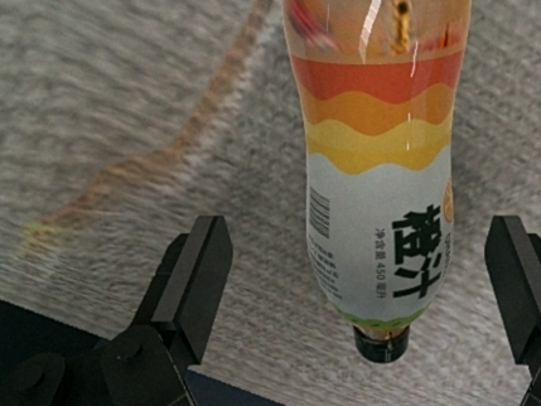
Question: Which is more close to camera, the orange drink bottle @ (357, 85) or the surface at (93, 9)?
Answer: the orange drink bottle @ (357, 85)

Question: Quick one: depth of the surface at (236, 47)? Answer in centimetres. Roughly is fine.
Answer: 19 cm

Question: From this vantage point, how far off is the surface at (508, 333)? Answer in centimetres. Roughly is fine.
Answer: 11 cm

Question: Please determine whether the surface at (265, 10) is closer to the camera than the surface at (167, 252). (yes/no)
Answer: no

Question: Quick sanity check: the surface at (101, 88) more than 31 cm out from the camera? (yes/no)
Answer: no

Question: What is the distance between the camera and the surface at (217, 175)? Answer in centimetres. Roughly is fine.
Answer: 23 cm

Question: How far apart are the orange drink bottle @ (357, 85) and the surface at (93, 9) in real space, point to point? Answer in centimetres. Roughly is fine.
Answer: 14 cm

